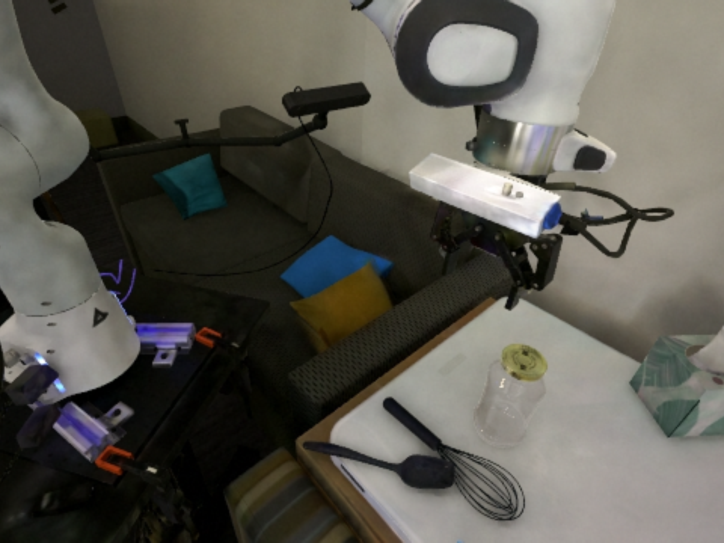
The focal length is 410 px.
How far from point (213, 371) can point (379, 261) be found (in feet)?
2.209

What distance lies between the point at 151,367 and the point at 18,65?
0.481 m

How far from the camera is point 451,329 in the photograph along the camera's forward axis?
0.969 meters

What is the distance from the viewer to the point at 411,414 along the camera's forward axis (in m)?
0.714

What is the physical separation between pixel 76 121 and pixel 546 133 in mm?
568

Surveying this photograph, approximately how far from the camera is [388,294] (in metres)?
1.187

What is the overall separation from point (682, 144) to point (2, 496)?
50.91 inches

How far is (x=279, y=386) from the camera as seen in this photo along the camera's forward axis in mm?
1056

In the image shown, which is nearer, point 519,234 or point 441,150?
point 519,234

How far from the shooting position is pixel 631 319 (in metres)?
1.053

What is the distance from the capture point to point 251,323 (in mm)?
826

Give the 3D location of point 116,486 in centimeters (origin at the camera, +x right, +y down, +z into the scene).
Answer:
(-33.8, 29.6, 56.2)

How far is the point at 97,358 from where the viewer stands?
0.607m

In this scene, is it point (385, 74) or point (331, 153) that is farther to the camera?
point (331, 153)

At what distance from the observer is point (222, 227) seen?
1.675 m

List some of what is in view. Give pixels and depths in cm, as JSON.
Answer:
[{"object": "dark spoon", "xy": [418, 468], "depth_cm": 65.5}, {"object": "green tissue box", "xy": [682, 412], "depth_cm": 69.3}, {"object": "gold jar lid", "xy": [521, 355], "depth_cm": 62.8}, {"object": "teal cushion", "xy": [186, 193], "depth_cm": 171.9}, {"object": "clear jar", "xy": [498, 427], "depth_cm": 66.4}, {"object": "black whisk", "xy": [418, 430], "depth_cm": 68.6}]

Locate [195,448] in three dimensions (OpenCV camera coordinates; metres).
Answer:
(-0.564, 0.599, 1.382)

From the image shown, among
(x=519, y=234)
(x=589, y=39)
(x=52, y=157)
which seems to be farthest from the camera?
(x=52, y=157)
